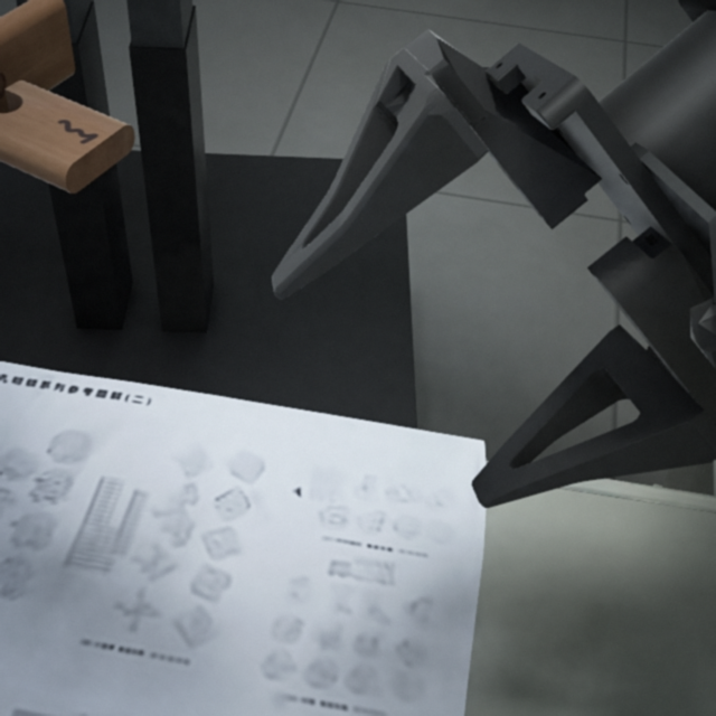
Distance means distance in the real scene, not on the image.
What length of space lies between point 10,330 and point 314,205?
1.345ft

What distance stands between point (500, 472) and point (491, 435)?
1.076 metres

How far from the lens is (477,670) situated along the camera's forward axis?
16.89 inches

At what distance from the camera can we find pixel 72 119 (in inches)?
11.70

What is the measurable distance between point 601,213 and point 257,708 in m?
1.478

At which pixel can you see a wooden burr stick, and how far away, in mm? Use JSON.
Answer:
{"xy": [77, 134], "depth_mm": 292}

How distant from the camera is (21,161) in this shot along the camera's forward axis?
28.8 cm

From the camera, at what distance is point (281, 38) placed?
2.113m

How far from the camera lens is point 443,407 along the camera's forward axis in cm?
145.1

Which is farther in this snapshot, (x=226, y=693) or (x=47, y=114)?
(x=226, y=693)

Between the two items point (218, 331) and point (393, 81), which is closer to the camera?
point (393, 81)

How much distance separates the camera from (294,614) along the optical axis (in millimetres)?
441

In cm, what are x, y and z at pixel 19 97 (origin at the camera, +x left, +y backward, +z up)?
(9.7, -30.4, 7.4)

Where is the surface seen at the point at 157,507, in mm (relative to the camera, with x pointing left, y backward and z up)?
(90, -475, -67)

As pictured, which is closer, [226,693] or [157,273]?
[226,693]

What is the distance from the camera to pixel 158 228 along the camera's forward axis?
1079 millimetres

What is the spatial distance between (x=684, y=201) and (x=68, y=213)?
887 mm

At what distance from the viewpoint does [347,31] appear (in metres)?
2.144
